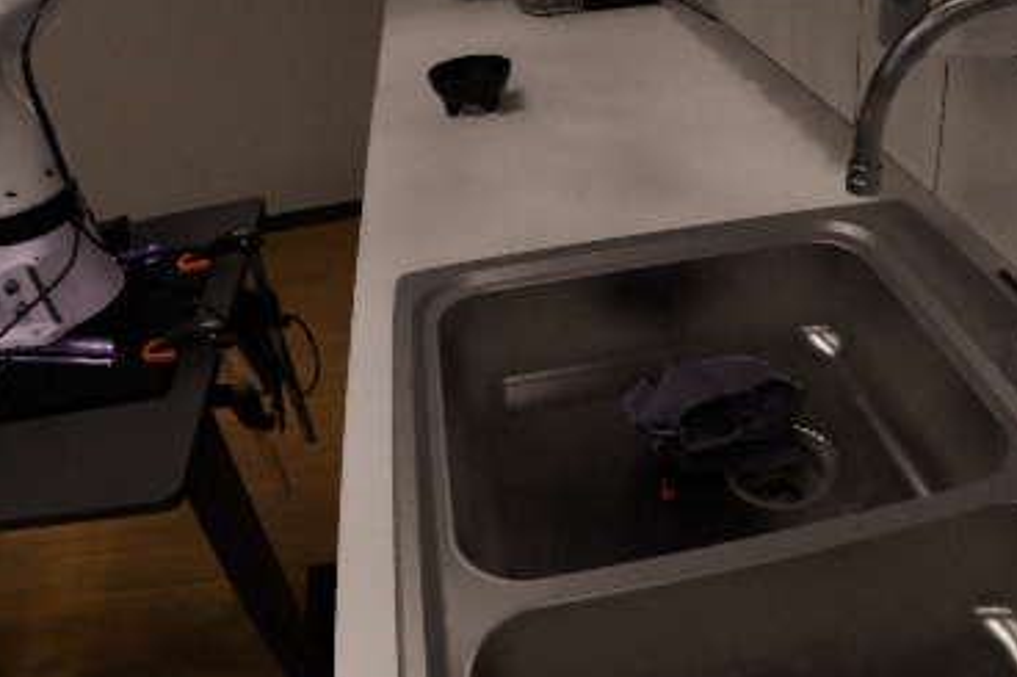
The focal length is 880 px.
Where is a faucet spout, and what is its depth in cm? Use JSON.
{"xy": [874, 100], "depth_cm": 48.0}
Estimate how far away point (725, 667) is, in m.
0.585
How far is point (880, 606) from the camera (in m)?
0.584
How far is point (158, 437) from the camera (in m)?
0.759
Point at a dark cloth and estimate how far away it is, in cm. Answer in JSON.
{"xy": [719, 396], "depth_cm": 73.5}
